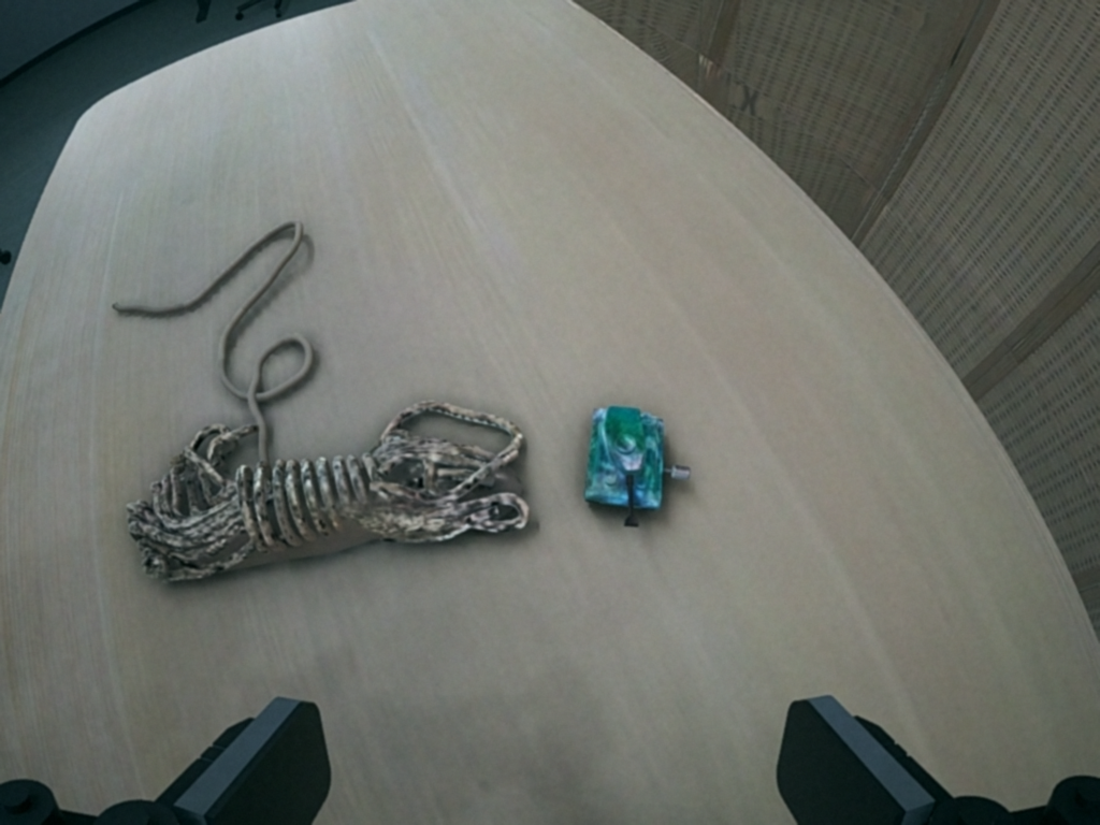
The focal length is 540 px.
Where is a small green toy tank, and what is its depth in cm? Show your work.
Location: (617, 438)
Endpoints: (588, 462), (690, 473)
Size in pixels = √((690 - 588)² + (473 - 462)²) = 103 px
True size ≈ 4.8 cm
Depth = focal length · true size / size in pixels = 540 · 4.8 / 103 = 25.2 cm
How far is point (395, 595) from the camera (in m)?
0.23
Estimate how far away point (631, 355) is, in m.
0.30
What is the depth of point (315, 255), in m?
0.33
